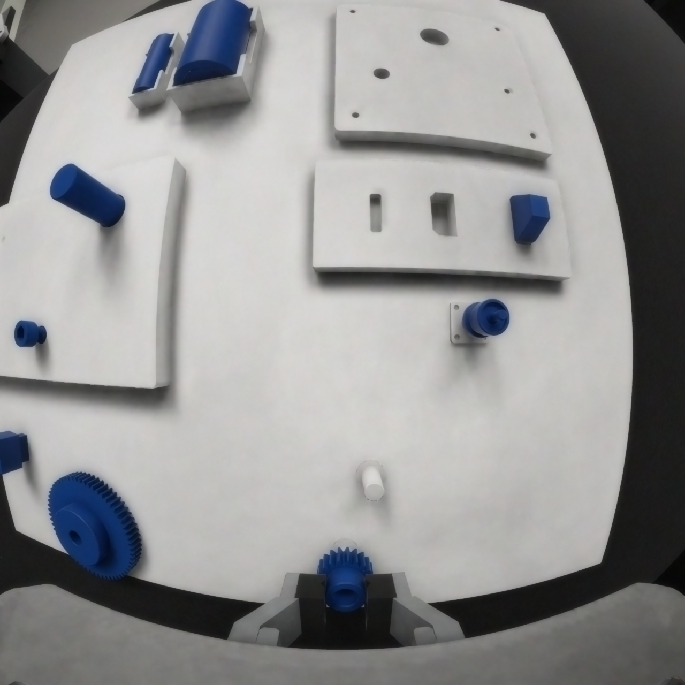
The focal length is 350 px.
Query: Give me the depth of the blue short cylinder at <96, 206>.
Result: 4.4 in
Query: Is it more than 10 in from the camera to point <440, 374>? Write 1 for yes and 0 for no.
Result: 0
Query: how far the blue small peg at <527, 228> from the blue toothed cylinder at <347, 571>
Result: 6.0 in
